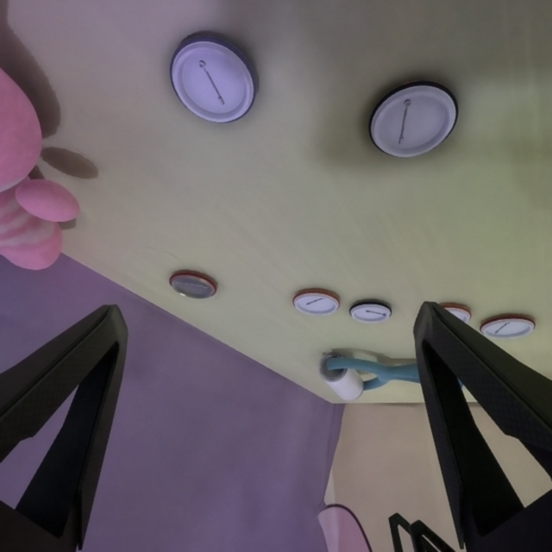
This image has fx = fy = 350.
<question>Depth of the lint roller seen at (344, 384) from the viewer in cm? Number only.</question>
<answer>50.5</answer>
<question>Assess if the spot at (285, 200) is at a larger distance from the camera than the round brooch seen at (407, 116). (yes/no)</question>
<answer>yes</answer>
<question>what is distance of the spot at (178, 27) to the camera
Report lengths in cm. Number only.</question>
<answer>16.5</answer>
